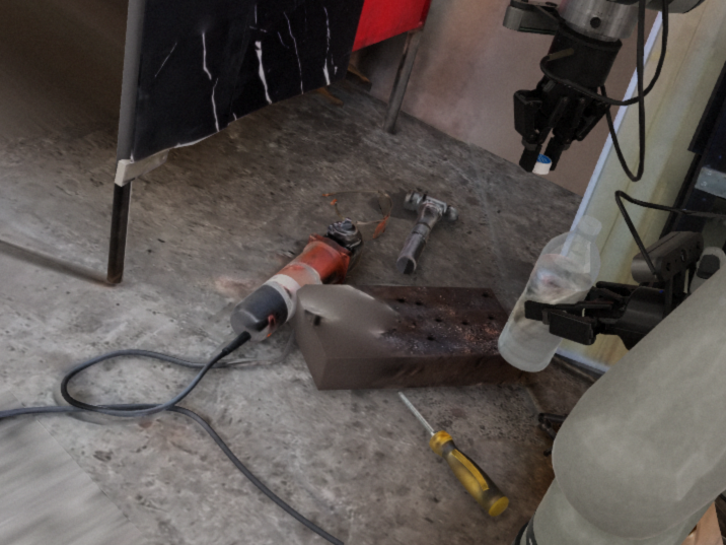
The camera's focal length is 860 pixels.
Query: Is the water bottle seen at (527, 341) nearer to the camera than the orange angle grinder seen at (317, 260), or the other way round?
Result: the water bottle
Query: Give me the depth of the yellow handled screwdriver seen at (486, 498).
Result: 985 millimeters
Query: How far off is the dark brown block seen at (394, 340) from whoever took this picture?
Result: 1126 millimeters
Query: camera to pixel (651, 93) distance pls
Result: 1195 millimeters
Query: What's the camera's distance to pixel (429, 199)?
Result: 1504 millimeters
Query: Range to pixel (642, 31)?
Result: 783 millimeters
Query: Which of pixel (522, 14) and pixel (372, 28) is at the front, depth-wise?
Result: pixel (522, 14)
